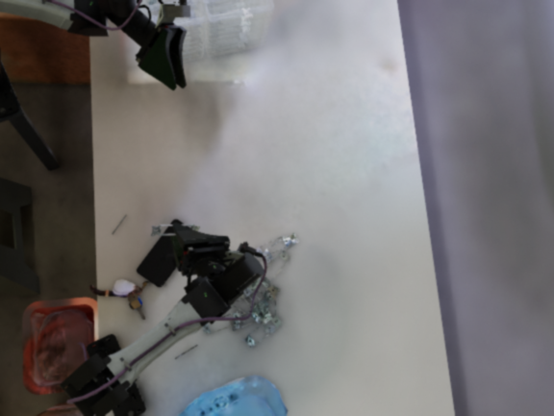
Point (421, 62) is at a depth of 2.59 m.
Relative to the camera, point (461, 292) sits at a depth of 2.39 m.
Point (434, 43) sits 2.62 m from the camera.
